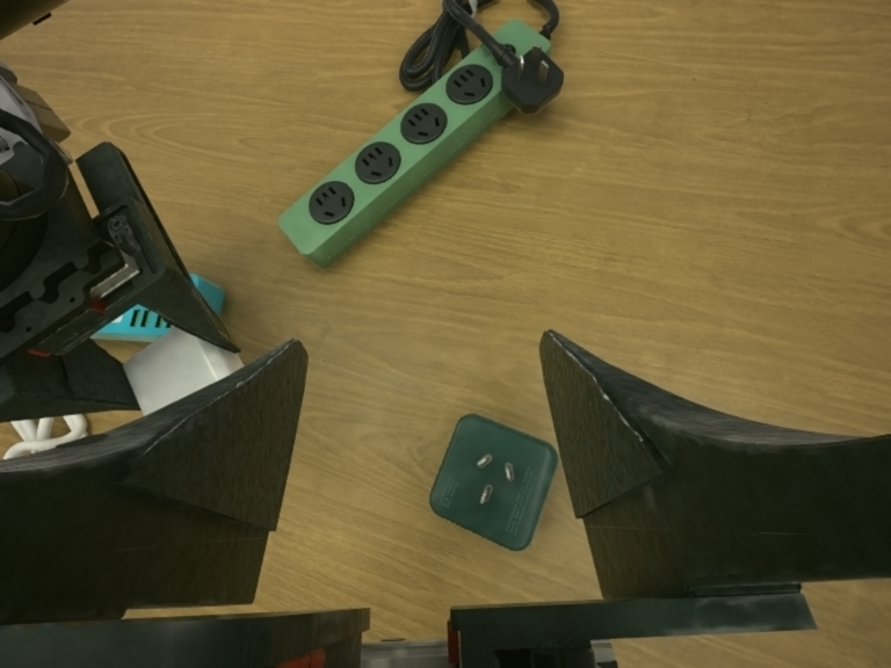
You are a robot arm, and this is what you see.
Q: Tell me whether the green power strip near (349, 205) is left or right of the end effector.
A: Left
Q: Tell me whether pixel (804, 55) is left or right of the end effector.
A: Right
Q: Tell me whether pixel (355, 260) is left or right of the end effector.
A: Left
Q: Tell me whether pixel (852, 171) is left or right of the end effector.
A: Right
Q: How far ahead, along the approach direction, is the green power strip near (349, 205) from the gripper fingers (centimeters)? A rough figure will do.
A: 17 centimeters
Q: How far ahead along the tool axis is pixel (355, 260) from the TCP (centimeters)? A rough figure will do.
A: 15 centimeters
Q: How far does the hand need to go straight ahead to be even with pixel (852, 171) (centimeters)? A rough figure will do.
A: 15 centimeters
